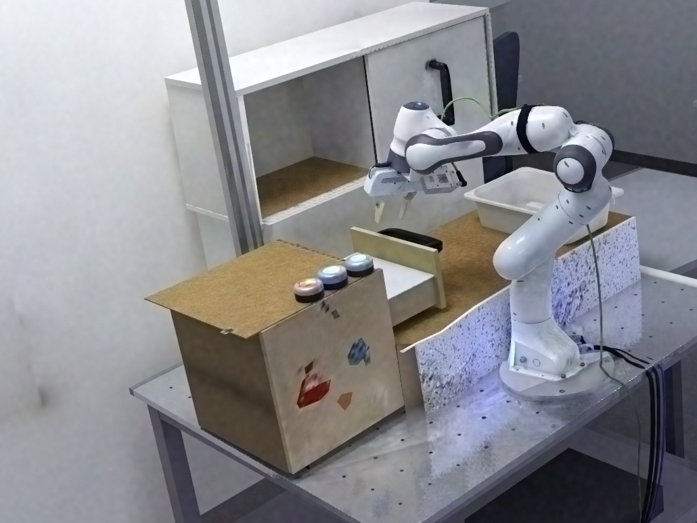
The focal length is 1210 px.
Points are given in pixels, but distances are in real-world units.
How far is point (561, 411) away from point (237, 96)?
45.77 inches

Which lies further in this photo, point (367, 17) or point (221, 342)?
point (367, 17)

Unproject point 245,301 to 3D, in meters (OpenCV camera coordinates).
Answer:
(-0.252, 0.097, 2.955)

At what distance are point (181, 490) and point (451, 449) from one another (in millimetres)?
997

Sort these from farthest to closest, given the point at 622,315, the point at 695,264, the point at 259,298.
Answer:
the point at 695,264 → the point at 622,315 → the point at 259,298

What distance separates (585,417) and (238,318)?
91.2cm

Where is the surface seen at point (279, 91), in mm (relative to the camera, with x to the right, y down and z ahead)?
(-210, -515, 3677)

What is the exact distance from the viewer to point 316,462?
117.59 inches

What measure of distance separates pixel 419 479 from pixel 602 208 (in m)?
0.800

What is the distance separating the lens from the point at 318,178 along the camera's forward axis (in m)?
3.607

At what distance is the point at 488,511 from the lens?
354.4cm

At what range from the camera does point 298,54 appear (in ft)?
11.334

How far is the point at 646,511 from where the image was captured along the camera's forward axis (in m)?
3.368

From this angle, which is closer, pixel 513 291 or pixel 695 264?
pixel 513 291

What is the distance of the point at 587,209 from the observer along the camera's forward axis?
2975 mm

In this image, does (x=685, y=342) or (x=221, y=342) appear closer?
(x=221, y=342)

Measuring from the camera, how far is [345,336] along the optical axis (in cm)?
296.6

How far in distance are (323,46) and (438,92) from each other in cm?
39.3

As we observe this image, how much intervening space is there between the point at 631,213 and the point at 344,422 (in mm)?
1630

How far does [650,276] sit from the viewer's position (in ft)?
12.148

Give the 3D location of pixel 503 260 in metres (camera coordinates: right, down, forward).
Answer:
(0.392, -0.002, 3.077)

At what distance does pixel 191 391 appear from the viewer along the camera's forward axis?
3.199m

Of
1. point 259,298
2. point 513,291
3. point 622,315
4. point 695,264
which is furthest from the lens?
point 695,264
